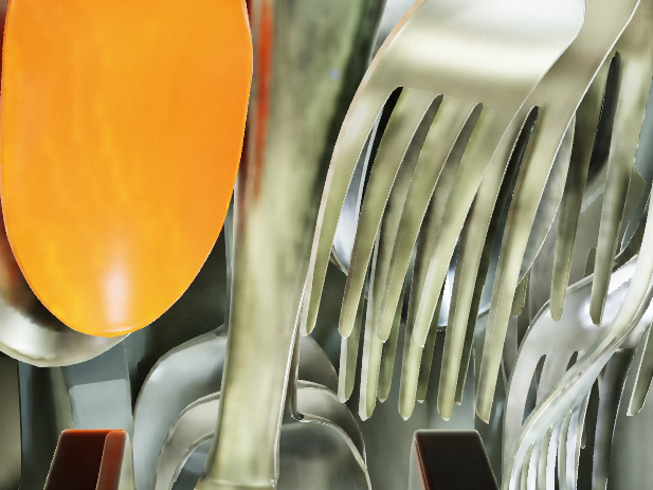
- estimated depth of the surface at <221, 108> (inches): 5.6
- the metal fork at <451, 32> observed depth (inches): 5.6
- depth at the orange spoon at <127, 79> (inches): 5.6
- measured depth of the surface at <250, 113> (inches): 5.8
